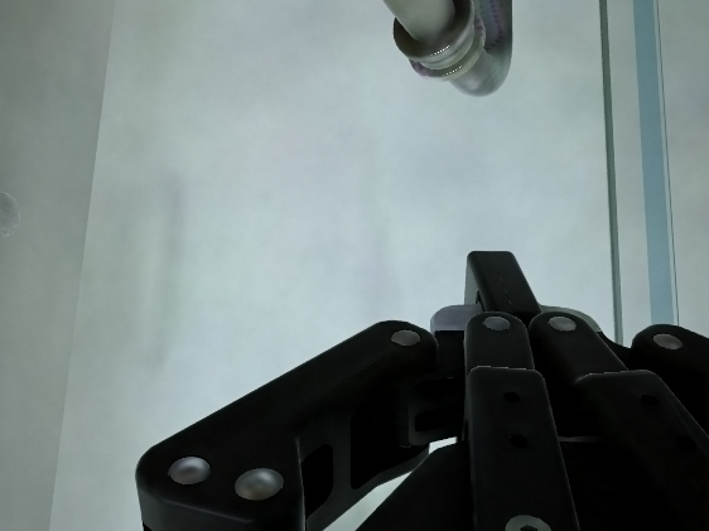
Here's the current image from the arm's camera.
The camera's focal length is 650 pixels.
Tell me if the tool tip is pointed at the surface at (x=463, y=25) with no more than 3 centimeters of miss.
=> No.
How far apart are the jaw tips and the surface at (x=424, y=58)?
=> 10.3 centimeters.
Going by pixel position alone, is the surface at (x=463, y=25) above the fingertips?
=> Yes.
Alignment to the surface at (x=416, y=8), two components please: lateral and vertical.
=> Left 1.5 centimeters, then up 6.3 centimeters.
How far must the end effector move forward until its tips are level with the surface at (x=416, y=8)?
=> 8.0 centimeters.
